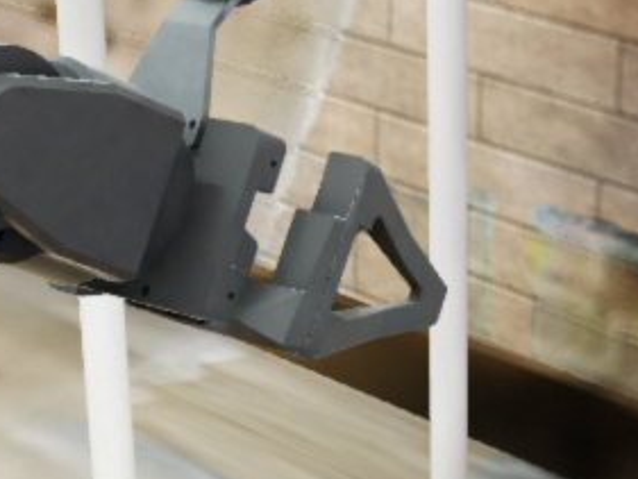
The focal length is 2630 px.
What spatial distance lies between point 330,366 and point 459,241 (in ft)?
1.231

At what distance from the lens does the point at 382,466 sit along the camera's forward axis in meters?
2.214

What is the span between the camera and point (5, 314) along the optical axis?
2.512m

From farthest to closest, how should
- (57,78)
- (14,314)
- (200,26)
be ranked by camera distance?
(14,314) > (200,26) > (57,78)

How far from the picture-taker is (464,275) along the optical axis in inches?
80.08

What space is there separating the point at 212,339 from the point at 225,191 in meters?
1.604

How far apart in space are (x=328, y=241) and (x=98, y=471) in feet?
3.235

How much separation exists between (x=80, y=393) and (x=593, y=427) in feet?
1.583

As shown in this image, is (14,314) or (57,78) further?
(14,314)

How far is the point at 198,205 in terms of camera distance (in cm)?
85.9

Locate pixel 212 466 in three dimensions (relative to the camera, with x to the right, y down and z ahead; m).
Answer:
(-0.090, 0.192, 2.221)

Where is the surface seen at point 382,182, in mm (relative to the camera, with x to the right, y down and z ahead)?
(21, -18, 859)

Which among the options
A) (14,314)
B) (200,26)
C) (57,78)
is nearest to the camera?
(57,78)

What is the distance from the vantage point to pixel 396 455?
7.324 feet

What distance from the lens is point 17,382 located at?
237.7 centimetres

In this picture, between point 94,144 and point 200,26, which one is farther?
point 200,26

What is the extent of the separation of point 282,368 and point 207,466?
0.193 metres

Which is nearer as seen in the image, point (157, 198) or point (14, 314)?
point (157, 198)

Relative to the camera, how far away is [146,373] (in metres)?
2.387

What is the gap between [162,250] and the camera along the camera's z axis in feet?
2.828

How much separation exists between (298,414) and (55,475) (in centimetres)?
22.9

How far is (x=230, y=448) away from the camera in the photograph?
2.250m

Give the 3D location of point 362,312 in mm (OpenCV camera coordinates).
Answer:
(14, 24, 879)
